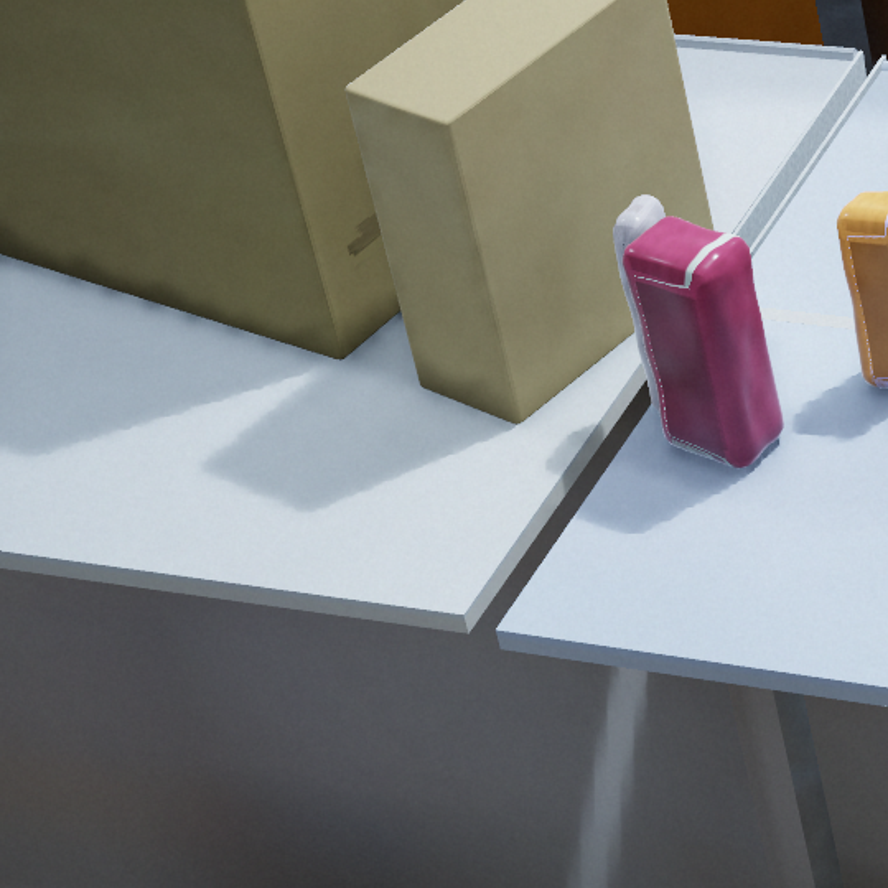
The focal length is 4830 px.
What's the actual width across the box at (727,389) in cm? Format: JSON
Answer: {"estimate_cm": 7}
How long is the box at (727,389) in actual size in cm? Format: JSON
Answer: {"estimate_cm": 16}
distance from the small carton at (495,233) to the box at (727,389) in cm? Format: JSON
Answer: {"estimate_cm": 18}
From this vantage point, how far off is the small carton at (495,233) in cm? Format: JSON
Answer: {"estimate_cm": 297}
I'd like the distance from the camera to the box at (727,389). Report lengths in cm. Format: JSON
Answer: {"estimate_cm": 291}
